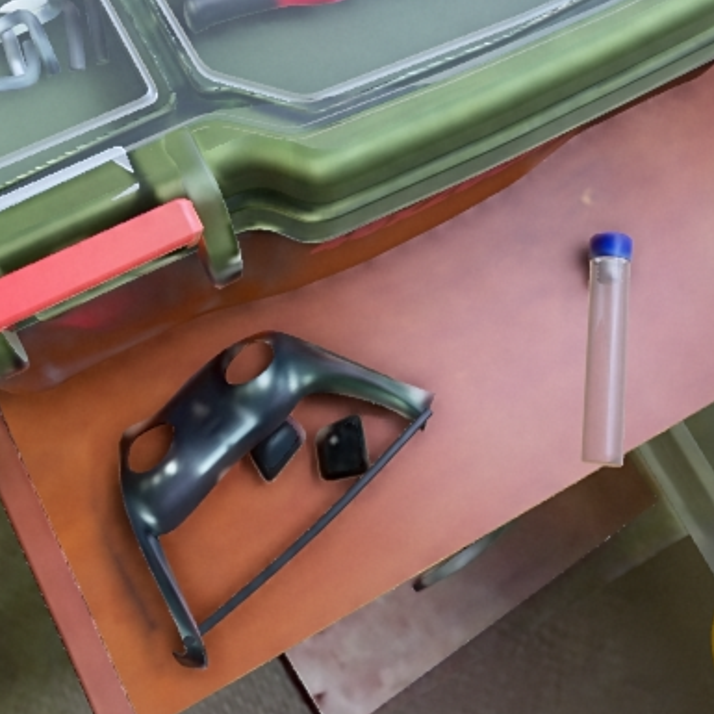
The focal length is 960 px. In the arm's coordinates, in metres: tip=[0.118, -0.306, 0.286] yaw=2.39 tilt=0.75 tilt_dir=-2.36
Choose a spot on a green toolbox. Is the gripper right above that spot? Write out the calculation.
Green toolbox: at (6, 91)
Going straight down, the gripper lands at: (242, 562)
Gap right in the picture ≈ -0.055 m
Gap up in the picture ≈ 0.117 m
Picture right, in the arm's axes = (cos(yaw), sin(yaw)) = (cos(2.39), sin(2.39)) = (-0.731, 0.683)
Picture up, in the arm's axes = (-sin(yaw), cos(yaw)) = (-0.683, -0.731)
Move = gap right × picture right + gap up × picture up = -0.055 × (-0.731, 0.683) + 0.117 × (-0.683, -0.731) = (-0.040, -0.123) m
Goal = tip + move = (0.118, -0.306) + (-0.040, -0.123) = (0.078, -0.429) m
Length of the move = √((-0.040)² + (-0.123)²) = 0.129 m
Lined up (within 0.02 m)? 0.129 ≥ 0.02, so no
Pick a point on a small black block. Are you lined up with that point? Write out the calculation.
Small black block: at (347, 455)
Going straight down, the gripper lands at: (242, 562)
Gap right in the picture ≈ 0.045 m
Gap up in the picture ≈ 0.040 m
Picture right, in the arm's axes = (cos(yaw), sin(yaw)) = (cos(2.39), sin(2.39)) = (-0.731, 0.683)
Picture up, in the arm's axes = (-sin(yaw), cos(yaw)) = (-0.683, -0.731)
Move = gap right × picture right + gap up × picture up = 0.045 × (-0.731, 0.683) + 0.040 × (-0.683, -0.731) = (-0.060, 0.001) m
Goal = tip + move = (0.118, -0.306) + (-0.060, 0.001) = (0.058, -0.305) m
Length of the move = √((-0.060)² + 0.001²) = 0.060 m
Lined up (within 0.02 m)? 0.060 ≥ 0.02, so no
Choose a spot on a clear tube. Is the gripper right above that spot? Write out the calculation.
Clear tube: at (601, 434)
Going straight down, the gripper lands at: (242, 562)
Gap right in the picture ≈ 0.151 m
Gap up in the picture ≈ 0.042 m
Picture right, in the arm's axes = (cos(yaw), sin(yaw)) = (cos(2.39), sin(2.39)) = (-0.731, 0.683)
Picture up, in the arm's axes = (-sin(yaw), cos(yaw)) = (-0.683, -0.731)
Move = gap right × picture right + gap up × picture up = 0.151 × (-0.731, 0.683) + 0.042 × (-0.683, -0.731) = (-0.139, 0.072) m
Goal = tip + move = (0.118, -0.306) + (-0.139, 0.072) = (-0.021, -0.234) m
Length of the move = √((-0.139)² + 0.072²) = 0.157 m
Lined up (within 0.02 m)? 0.157 ≥ 0.02, so no
